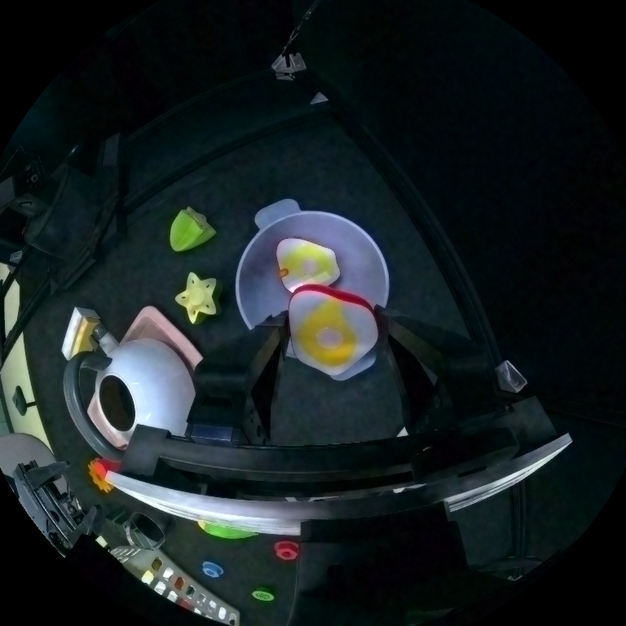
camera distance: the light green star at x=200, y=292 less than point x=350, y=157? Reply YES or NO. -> YES.
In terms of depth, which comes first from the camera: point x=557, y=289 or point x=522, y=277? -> Point x=557, y=289.
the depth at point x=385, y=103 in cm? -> Approximately 18.5 centimeters.
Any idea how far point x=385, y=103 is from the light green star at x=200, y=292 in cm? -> Approximately 28.2 centimeters.
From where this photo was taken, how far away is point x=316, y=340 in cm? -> Approximately 13.8 centimeters.
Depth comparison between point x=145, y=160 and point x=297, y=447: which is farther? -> Point x=145, y=160.
